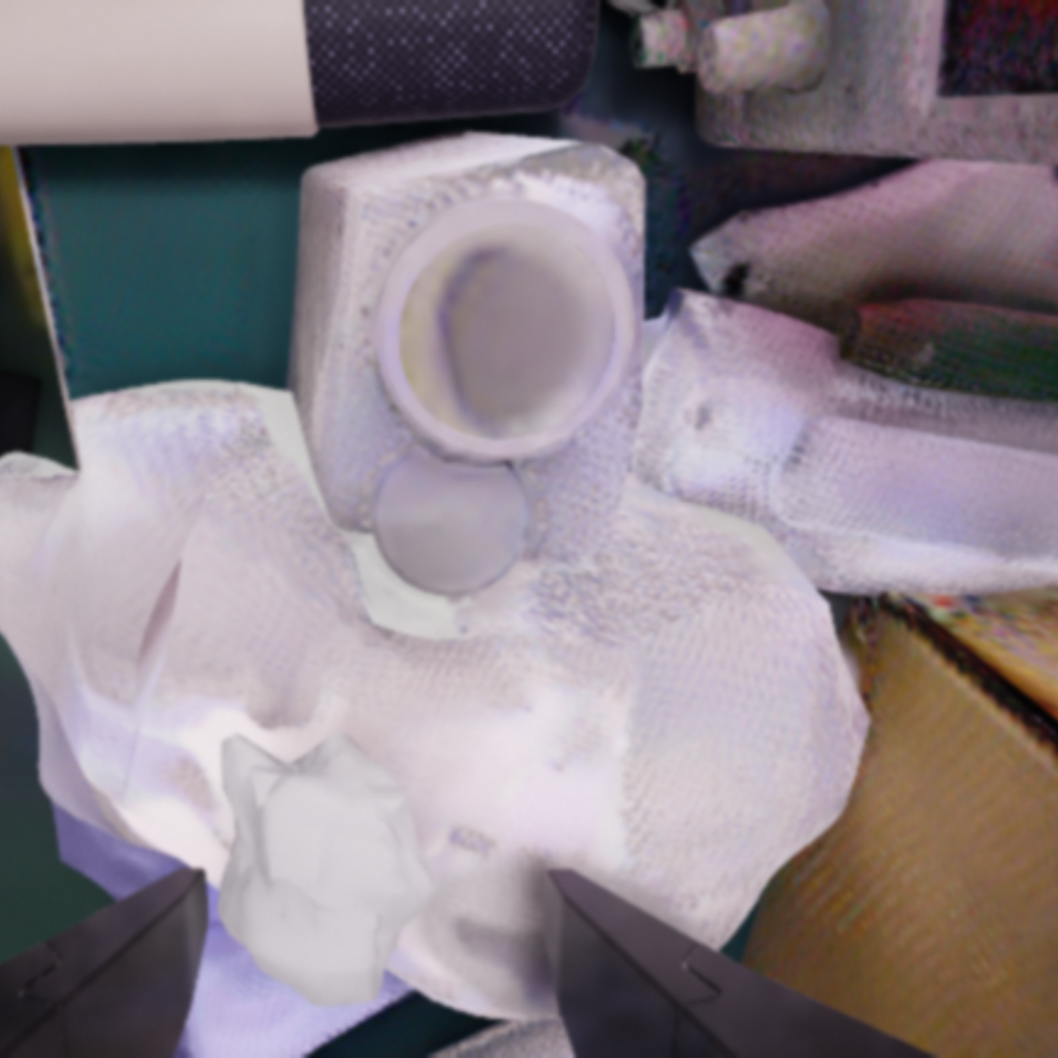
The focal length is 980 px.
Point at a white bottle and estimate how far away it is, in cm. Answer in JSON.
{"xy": [459, 353], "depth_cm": 14.7}
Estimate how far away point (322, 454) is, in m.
0.170
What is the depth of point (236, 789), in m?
0.154
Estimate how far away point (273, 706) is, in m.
0.164
